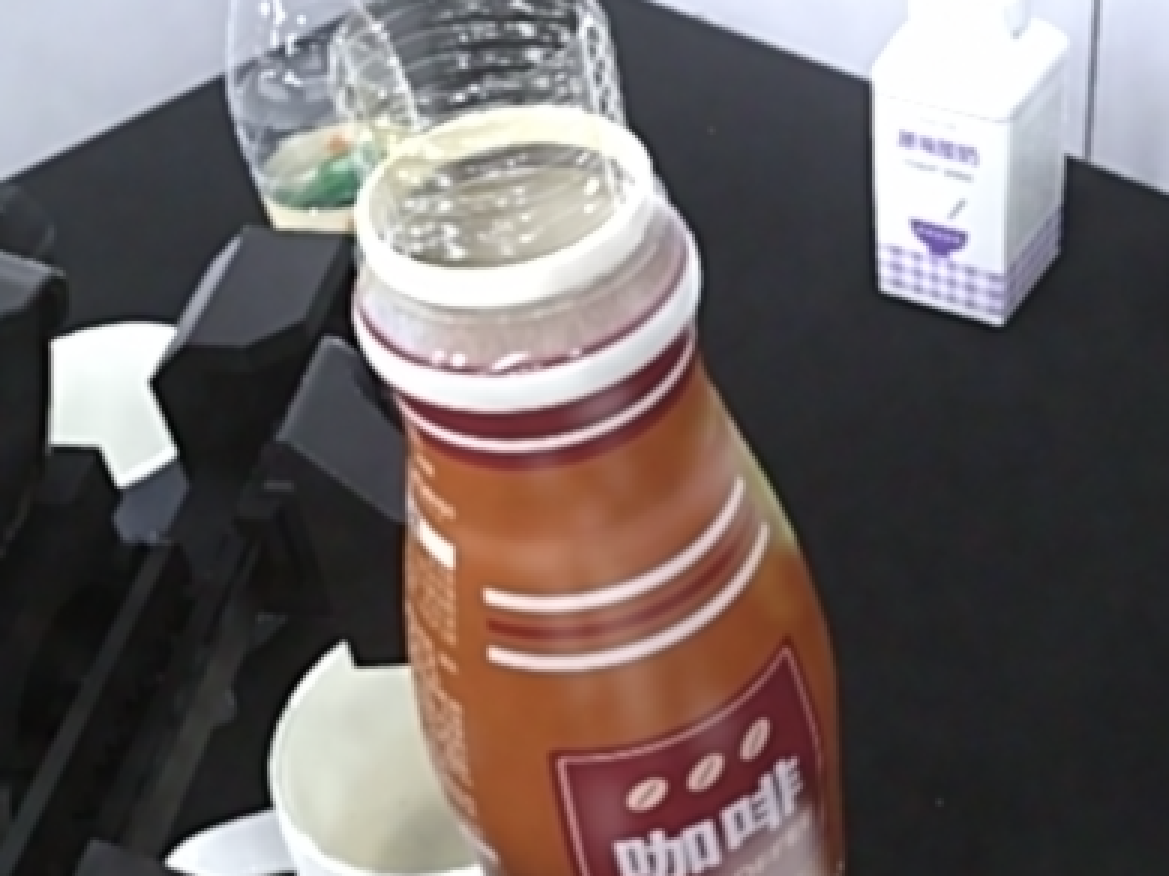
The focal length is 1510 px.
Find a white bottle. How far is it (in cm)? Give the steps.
Pixel: (957, 133)
Endpoints: (876, 138), (1063, 138)
Size in pixels = 1063 − 876 = 187 px
Physical size ≈ 7.2 cm
Distance = focal length × physical size / size in pixels = 1510 × 7.2 / 187 = 58.1 cm
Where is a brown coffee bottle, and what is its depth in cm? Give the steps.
Pixel: (639, 748)
Endpoints: (405, 559), (746, 445)
Size in pixels = √((746 − 405)² + (559 − 445)²) = 360 px
Physical size ≈ 4.3 cm
Distance = focal length × physical size / size in pixels = 1510 × 4.3 / 360 = 18.0 cm
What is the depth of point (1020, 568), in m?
0.489
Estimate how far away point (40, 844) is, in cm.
20.5
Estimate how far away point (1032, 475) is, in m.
0.519
